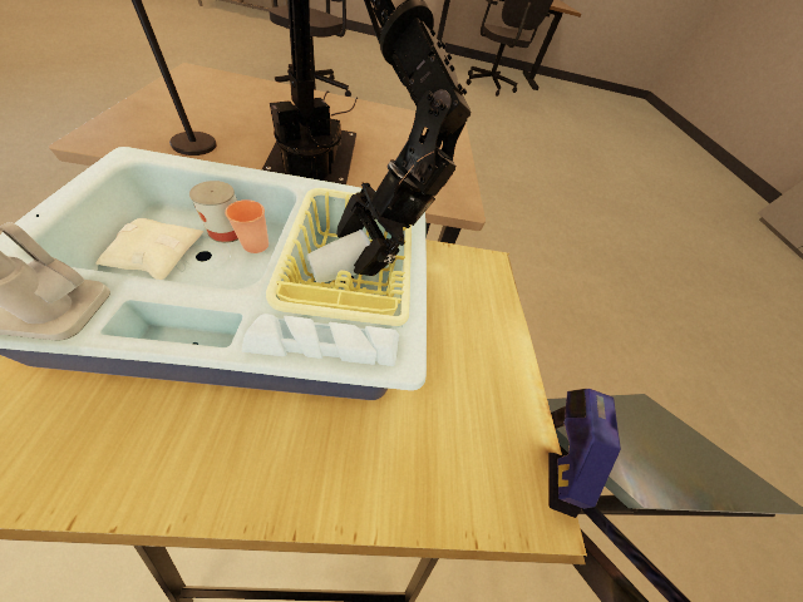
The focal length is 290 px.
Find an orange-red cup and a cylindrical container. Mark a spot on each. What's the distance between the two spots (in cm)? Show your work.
Orange-red cup: pixel (255, 227), depth ≈ 33.2 cm
Cylindrical container: pixel (211, 216), depth ≈ 33.4 cm
Gap in the image plane ≈ 5.4 cm
Depth gap = 33.4 − 33.2 = 0.2 cm
Straight-line distance = √(gap in the image plane² + depth gap²) = √(5.4² + 0.2²) = 5.4 cm
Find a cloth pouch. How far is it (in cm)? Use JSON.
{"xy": [129, 247], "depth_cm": 31.9}
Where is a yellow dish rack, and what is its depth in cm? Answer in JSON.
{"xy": [382, 307], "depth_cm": 29.4}
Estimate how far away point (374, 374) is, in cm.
23.7
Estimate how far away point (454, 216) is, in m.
0.562
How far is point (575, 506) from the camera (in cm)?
27.0
